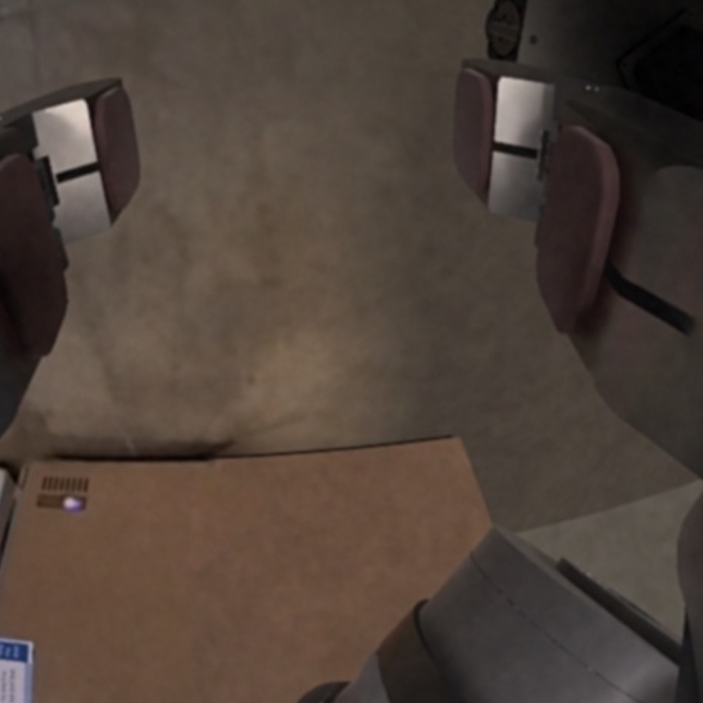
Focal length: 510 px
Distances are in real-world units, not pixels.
A straight line from the point at [390, 677] to the point at [17, 370] would be 3.9 inches long.
Going straight from the point at [396, 641] to the point at [553, 677] covers 1.7 inches.
The point at [648, 295] sits 2.3 inches from the camera.
The estimated depth of the point at [396, 641] from the camera is 4.4 inches.
